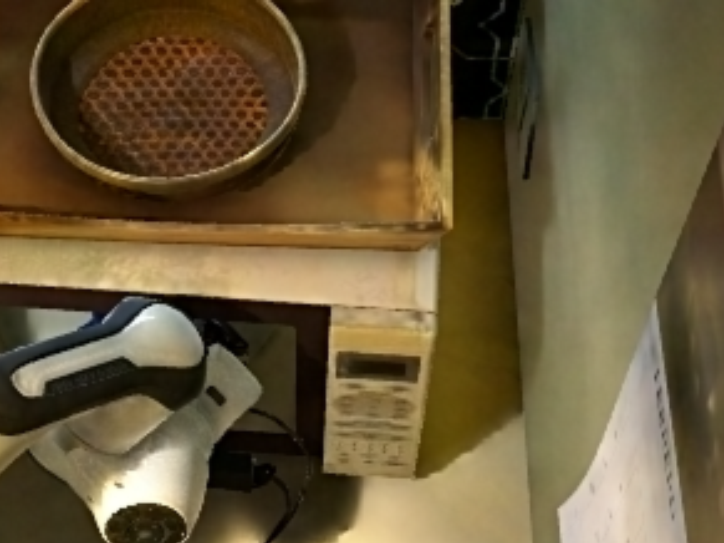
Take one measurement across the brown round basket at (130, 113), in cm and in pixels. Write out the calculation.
Physical size ≈ 24.8 cm
Opposite edges: (32, 100), (302, 100)
Apparent size = 302 − 32 = 270 px
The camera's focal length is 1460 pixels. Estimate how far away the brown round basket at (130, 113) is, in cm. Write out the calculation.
Distance = focal length × physical size ÷ apparent size = 1460 × 24.8 ÷ 270 = 134.1 cm
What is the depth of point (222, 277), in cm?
129.4
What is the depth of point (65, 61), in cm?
138.1
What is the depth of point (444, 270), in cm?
167.1
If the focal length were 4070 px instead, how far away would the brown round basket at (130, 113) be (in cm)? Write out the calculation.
Distance = focal length × physical size ÷ apparent size = 4070 × 24.8 ÷ 270 = 373.8 cm
